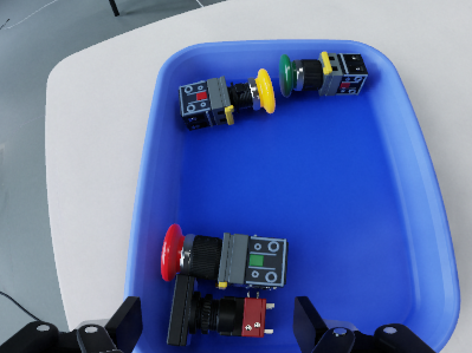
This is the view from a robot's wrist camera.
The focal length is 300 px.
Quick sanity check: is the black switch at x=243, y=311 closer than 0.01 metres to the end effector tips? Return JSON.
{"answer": false}

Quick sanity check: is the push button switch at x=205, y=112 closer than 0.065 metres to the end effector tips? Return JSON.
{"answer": false}

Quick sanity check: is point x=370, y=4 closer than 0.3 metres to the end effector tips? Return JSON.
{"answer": false}

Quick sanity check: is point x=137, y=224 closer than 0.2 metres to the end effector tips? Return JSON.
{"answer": true}

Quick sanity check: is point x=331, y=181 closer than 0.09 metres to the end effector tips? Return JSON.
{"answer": false}

